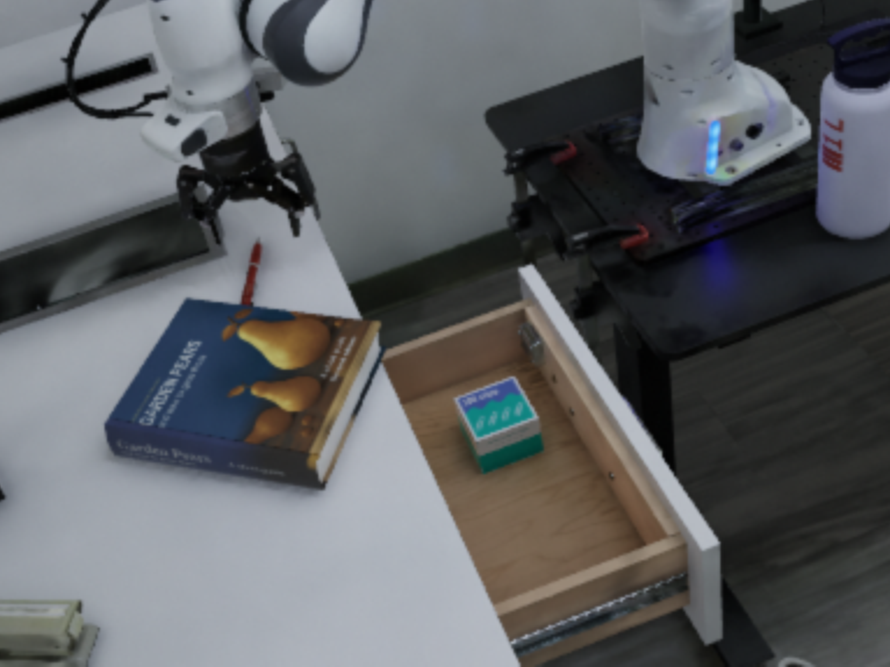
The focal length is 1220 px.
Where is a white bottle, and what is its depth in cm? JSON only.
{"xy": [860, 152], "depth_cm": 140.2}
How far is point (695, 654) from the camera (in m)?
1.91
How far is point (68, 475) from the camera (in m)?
1.26
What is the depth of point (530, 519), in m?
1.30
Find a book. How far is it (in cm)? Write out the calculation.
Location: (282, 379)
Endpoints: (139, 370), (360, 407)
Apparent size = √((360 - 139)² + (407 - 370)²) = 224 px
Actual size ≈ 24.1 cm
Distance from the camera = focal length × actual size / apparent size = 1220 × 24.1 / 224 = 131.3 cm
